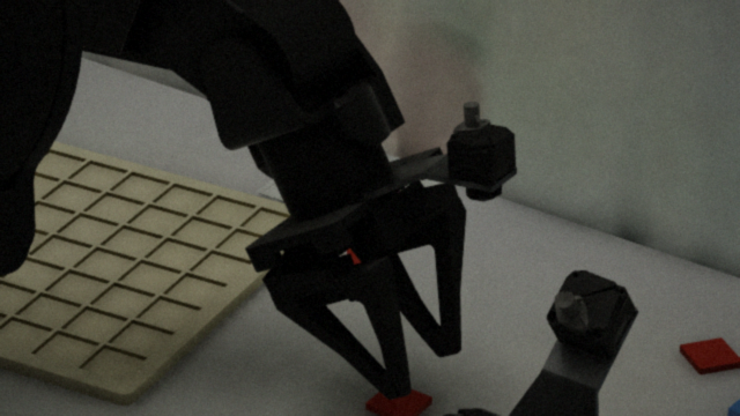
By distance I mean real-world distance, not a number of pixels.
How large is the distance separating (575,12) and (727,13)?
9.6 centimetres

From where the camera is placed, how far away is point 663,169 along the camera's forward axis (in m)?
1.501

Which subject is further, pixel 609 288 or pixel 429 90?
pixel 429 90

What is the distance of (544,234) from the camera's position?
1.527 meters

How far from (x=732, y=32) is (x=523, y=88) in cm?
14.5

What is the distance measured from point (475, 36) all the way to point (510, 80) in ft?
0.116

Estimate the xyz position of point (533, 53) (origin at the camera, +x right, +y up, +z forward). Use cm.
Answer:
(9.7, 9.1, 153.0)

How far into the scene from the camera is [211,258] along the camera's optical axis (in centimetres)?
147.8

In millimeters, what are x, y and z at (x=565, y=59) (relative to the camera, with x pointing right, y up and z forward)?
(115, 87, 1513)

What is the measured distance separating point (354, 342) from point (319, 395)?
73mm

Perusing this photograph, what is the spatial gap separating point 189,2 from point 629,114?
0.333m

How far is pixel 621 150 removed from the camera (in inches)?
59.46

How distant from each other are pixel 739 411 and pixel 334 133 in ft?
0.816

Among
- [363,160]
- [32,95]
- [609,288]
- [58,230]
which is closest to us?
[32,95]

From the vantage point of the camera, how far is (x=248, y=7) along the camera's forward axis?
49.70 inches

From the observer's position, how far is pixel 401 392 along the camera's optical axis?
1299 millimetres

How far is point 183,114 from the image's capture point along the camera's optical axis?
164.6cm

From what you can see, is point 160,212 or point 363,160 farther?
point 160,212

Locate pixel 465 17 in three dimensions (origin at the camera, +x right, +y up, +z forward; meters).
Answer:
(0.057, 0.114, 1.553)

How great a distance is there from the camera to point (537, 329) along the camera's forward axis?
56.36 inches

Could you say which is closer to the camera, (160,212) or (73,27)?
(73,27)

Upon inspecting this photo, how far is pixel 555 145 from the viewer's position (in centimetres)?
153.4

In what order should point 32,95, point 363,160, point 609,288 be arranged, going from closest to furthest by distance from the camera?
point 32,95 → point 609,288 → point 363,160
